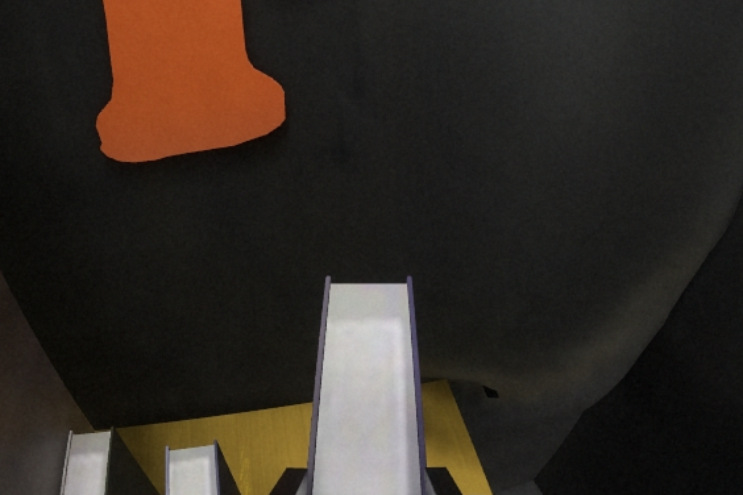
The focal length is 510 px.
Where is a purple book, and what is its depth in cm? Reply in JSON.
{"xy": [365, 357], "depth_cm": 17.8}
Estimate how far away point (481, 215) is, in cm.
29.8
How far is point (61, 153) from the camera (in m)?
0.366
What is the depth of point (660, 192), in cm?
27.9
